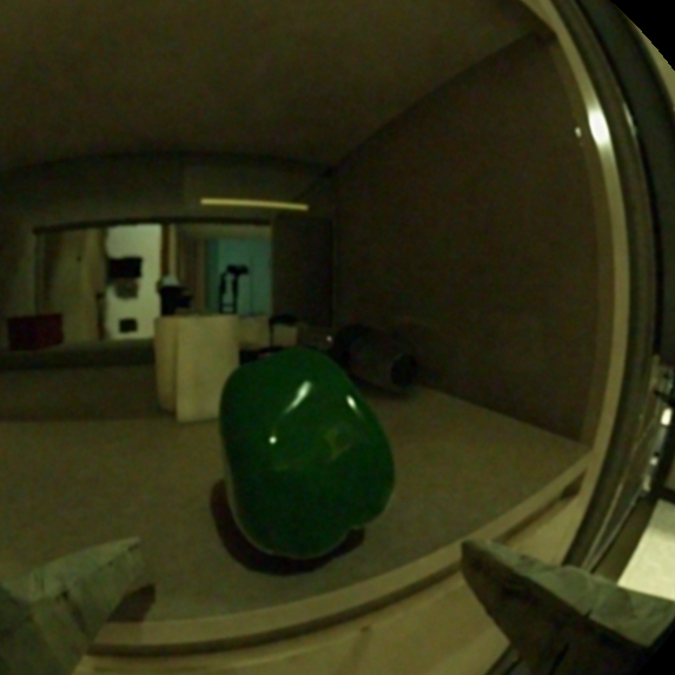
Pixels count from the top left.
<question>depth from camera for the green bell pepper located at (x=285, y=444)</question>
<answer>Around 4 inches</answer>
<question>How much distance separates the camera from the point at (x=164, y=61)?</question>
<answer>Around 10 inches</answer>
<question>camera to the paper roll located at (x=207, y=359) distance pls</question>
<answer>Around 12 inches</answer>
